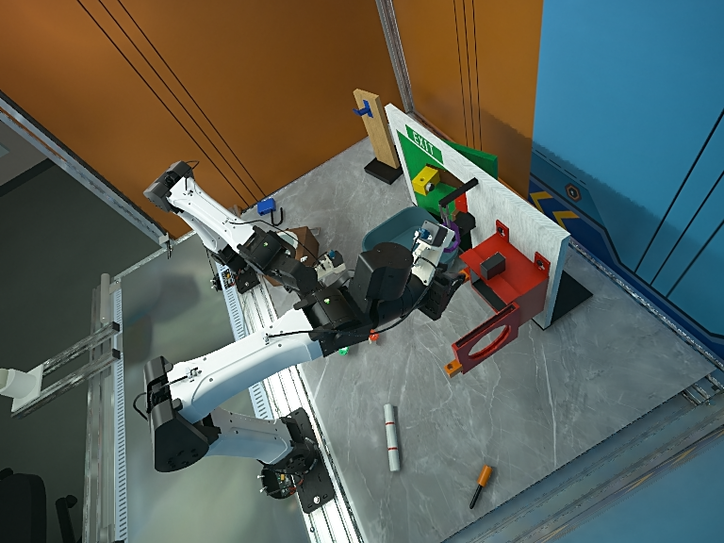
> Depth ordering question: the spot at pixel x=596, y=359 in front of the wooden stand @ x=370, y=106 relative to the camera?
yes
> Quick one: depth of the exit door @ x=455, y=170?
27.5 in
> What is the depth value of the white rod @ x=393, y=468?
28.3 in
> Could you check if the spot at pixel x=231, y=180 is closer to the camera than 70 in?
yes
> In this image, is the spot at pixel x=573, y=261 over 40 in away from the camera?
no
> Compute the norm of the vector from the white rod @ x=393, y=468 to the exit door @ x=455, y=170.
23.0 in
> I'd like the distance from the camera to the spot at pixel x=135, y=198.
47.2 in
